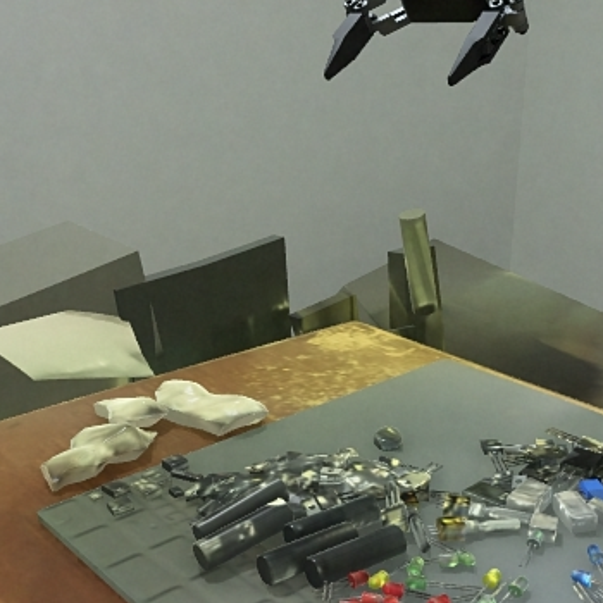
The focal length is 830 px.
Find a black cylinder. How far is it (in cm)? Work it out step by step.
Pixel: (359, 553)
Opposite edges: (306, 575), (406, 536)
Apparent size = √((406 − 306)² + (575 − 536)²) = 107 px
True size ≈ 4.8 cm
Distance = focal length × true size / apparent size = 830 × 4.8 / 107 = 37.2 cm
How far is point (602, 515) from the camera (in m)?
0.391
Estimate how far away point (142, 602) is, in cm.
33.9
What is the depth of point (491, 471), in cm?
44.1
